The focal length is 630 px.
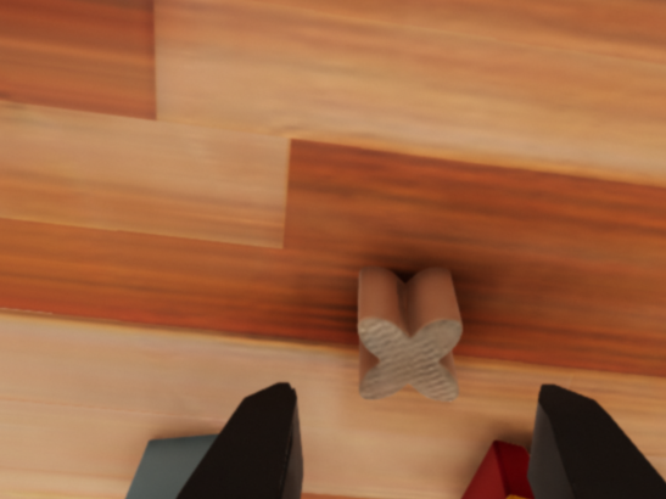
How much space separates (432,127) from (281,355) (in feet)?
0.259

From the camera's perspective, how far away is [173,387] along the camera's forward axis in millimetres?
191

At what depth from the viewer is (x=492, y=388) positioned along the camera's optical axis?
0.186 metres

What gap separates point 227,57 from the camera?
0.477ft

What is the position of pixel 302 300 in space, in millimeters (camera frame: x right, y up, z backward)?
(-8, -14, -175)

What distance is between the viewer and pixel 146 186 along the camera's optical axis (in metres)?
0.161

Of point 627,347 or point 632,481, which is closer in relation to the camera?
point 632,481

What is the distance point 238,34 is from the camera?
0.469ft

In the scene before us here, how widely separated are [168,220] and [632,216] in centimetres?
11.9

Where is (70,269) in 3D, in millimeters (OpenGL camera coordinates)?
(-69, -5, -174)

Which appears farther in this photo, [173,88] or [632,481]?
[173,88]

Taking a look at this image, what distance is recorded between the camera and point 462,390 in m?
0.187

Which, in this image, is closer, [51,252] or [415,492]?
[51,252]

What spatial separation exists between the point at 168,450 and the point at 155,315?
0.147 ft

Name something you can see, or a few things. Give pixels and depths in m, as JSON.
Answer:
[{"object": "wooden cross-shaped block", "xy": [417, 340], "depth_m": 0.149}]

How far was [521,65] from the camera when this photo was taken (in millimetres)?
142

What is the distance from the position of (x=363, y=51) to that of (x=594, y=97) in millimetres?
55

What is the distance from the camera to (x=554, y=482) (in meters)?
0.113
